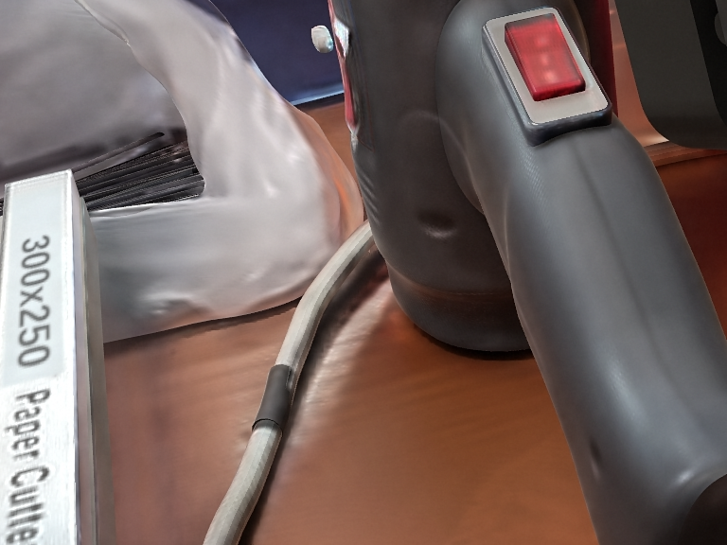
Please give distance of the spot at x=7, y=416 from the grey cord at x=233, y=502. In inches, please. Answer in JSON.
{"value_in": 2.4}
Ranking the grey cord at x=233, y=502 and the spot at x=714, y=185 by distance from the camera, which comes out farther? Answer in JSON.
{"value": "spot at x=714, y=185"}
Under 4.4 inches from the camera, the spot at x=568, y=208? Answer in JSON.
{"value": false}
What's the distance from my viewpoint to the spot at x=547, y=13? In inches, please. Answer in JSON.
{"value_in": 10.9}
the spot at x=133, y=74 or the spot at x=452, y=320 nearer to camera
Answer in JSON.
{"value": "spot at x=452, y=320"}
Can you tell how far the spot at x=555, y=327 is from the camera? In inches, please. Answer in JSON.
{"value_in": 9.9}
